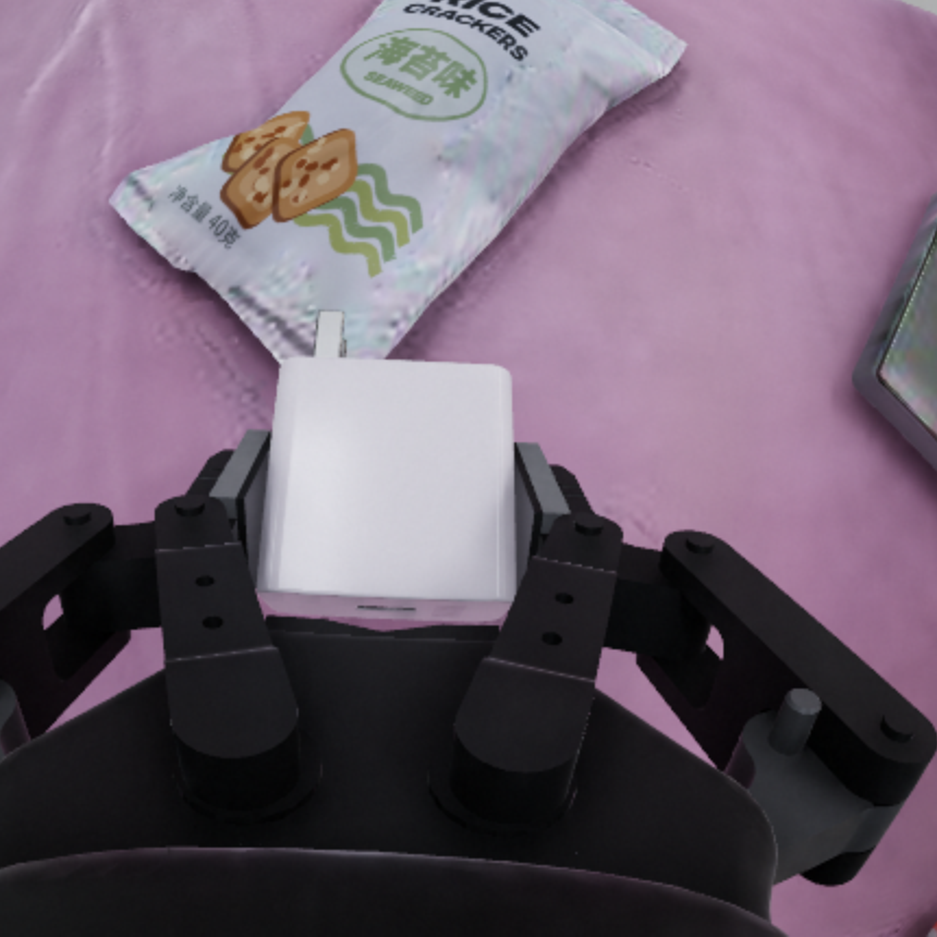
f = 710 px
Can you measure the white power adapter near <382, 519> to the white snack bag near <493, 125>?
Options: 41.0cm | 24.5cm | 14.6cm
14.6cm
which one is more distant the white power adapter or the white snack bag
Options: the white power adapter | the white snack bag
the white snack bag
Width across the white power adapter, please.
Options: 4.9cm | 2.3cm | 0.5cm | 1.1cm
4.9cm
